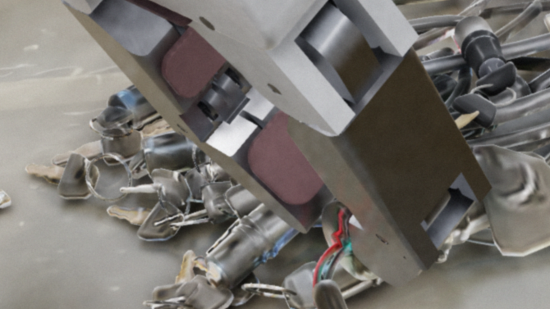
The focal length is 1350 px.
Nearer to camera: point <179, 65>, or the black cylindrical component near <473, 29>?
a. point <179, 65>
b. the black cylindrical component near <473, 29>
a
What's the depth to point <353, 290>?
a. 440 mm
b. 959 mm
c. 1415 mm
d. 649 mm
d
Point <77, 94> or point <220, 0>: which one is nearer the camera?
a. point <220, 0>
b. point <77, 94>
a
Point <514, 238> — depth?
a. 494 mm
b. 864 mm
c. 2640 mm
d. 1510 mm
a
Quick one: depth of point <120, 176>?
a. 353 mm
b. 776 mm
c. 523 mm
b
